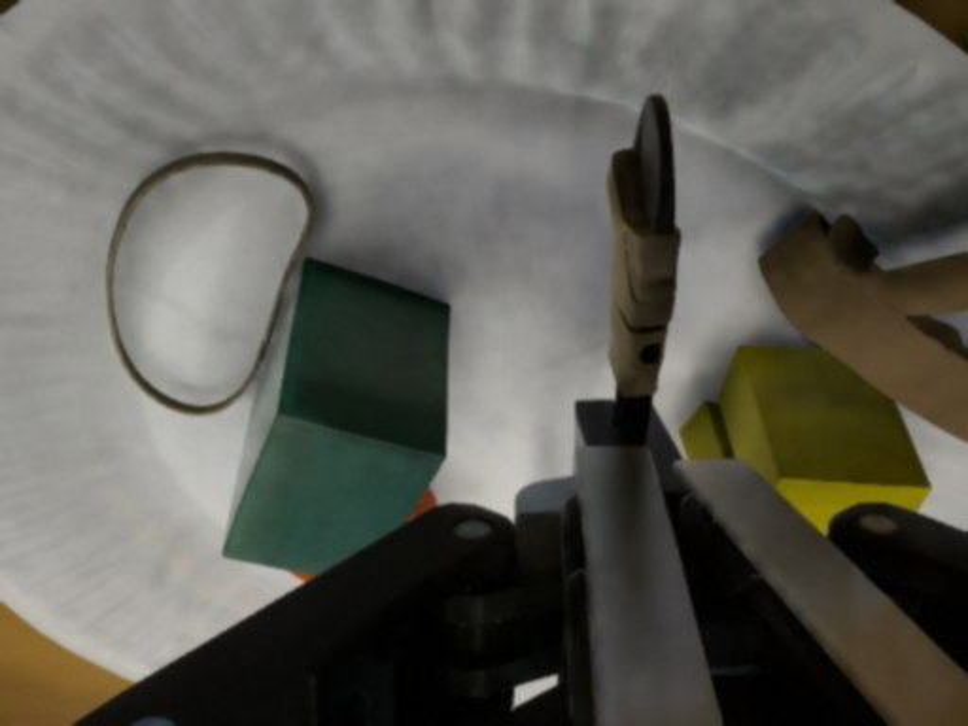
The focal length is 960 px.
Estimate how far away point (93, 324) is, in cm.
17.7
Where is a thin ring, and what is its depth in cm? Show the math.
Pixel: (131, 205)
Opposite edges: (109, 242), (279, 307)
Apparent span = √((279 - 109)² + (307 - 242)²) = 182 px
Real span ≈ 3.0 cm
Depth = focal length · real span / apparent span = 960 · 3.0 / 182 = 15.8 cm
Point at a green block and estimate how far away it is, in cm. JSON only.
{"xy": [339, 348], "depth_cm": 15.5}
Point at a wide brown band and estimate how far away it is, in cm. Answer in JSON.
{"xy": [912, 286], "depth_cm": 14.4}
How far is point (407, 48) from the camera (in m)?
0.13
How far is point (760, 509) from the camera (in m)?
0.11
